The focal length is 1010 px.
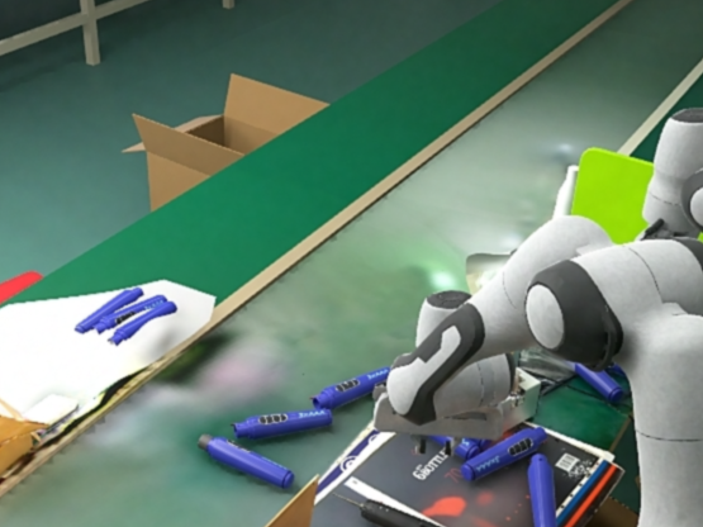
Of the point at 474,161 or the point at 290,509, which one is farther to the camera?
the point at 474,161

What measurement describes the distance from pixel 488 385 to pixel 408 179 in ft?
4.339

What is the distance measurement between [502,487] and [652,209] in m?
0.509

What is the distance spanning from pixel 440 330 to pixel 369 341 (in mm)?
743

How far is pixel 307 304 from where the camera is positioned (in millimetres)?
2134

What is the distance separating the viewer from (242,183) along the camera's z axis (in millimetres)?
2583

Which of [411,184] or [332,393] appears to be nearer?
[332,393]

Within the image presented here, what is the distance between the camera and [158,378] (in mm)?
1899

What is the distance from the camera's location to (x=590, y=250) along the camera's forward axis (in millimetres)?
1118

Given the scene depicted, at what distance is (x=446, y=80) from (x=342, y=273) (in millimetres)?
1210

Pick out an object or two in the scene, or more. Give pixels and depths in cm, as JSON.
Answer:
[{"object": "blue casing", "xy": [492, 459], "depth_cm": 168.0}]

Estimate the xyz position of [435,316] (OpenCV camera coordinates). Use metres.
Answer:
(0.119, 0.075, 1.450)

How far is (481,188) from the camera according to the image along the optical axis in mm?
2631

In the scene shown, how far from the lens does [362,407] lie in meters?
1.852

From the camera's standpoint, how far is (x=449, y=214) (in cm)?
250.0

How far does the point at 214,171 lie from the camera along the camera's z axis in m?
3.312

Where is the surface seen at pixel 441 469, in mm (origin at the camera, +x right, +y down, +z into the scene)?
(151, 346, 1703)
